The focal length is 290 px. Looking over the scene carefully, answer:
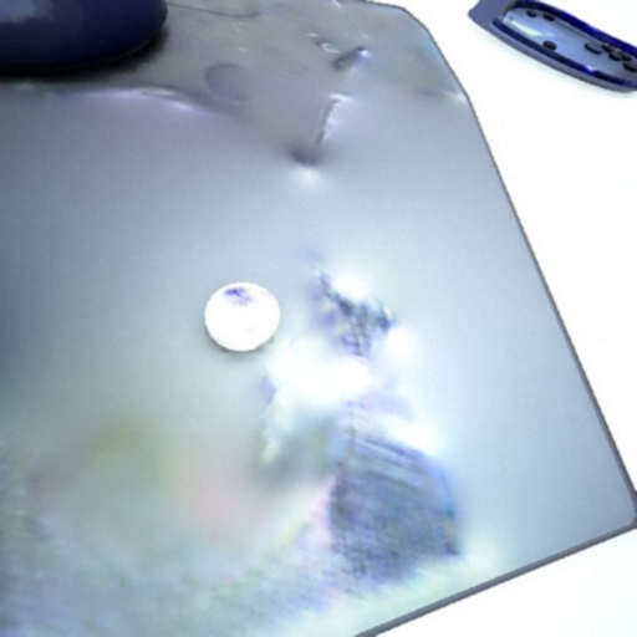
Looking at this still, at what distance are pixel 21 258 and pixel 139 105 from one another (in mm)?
82

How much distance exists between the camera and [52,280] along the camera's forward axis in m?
0.080

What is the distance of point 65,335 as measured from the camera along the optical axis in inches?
2.92

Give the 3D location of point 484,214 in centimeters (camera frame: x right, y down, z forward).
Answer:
(7.5, -4.7, 12.9)

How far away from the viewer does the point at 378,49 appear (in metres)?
0.186

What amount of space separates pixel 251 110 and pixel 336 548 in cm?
16.6

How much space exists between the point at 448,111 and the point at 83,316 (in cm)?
20.3

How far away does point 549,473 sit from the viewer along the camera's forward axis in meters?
0.081

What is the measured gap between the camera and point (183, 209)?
9.9cm

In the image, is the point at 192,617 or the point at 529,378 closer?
the point at 192,617

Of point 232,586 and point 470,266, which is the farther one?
point 470,266

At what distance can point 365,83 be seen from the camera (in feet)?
0.532

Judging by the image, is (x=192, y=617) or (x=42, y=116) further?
(x=42, y=116)

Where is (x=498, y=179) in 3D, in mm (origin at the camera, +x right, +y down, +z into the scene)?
(90, -69, 143)

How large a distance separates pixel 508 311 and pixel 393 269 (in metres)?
0.045

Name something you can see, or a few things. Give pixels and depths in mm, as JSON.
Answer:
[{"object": "small disc", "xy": [237, 324], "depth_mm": 78}]

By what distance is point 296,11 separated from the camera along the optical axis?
0.619ft

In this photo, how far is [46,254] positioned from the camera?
0.272 ft
